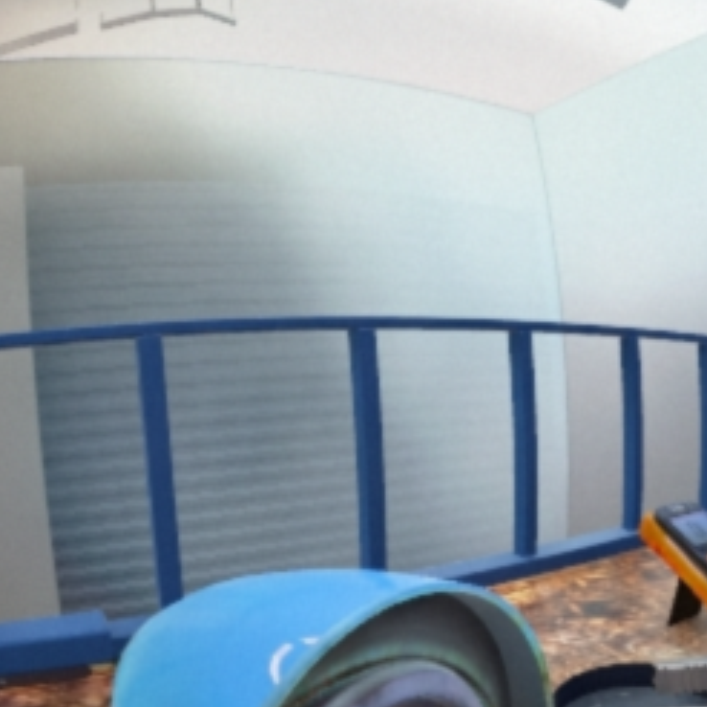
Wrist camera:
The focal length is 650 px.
Which is nearer to the camera, would you say: pixel <73, 625> or pixel <630, 599>?
Answer:
Of pixel <73, 625> and pixel <630, 599>, the lower depth value goes to pixel <73, 625>.
Not the pixel distance, the real one: how far is pixel <487, 653> from pixel <409, 326>? Use centimetres.
Answer:
Pixel <487, 653> and pixel <409, 326> sit about 47.3 centimeters from each other.
distance from camera to pixel <409, 326>? Use centimetres.
Answer:
From the look of it, pixel <409, 326> is 68.2 centimeters from the camera.
What's the camera depth reading for pixel <665, 538>? Use centimetres.
Answer:
The distance from the camera to pixel <665, 538> is 53.9 centimeters.
Would you say pixel <639, 409> sits under 200 centimeters away from the camera?
Answer:
yep
Which of pixel <487, 653> and pixel <449, 702> is at the front, depth-wise?
Answer:
Of pixel <487, 653> and pixel <449, 702>, the one in front from the camera's view is pixel <449, 702>.
Report the point-to-point distance between pixel <639, 409> and pixel <449, 702>. Use centimetres.
Answer:
The real-world distance between pixel <639, 409> and pixel <449, 702> is approximately 75.9 centimeters.
